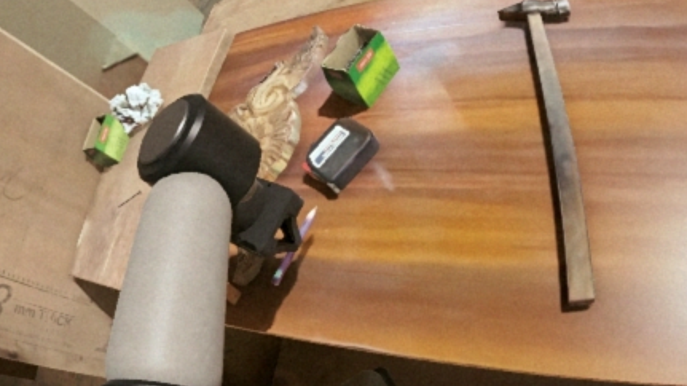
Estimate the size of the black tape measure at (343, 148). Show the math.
Actual size ≈ 8.6 cm
Edge pixels: (317, 178), (364, 126)
Apparent size = sqrt((364 - 317)^2 + (178 - 126)^2) = 70 px
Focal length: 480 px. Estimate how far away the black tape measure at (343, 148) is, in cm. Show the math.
Depth = focal length * actual size / apparent size = 480 * 8.6 / 70 = 59.0 cm
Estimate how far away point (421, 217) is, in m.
0.52
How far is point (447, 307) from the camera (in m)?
0.47
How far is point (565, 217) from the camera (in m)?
0.42
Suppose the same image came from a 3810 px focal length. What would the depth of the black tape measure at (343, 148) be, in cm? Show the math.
Depth = focal length * actual size / apparent size = 3810 * 8.6 / 70 = 468.1 cm
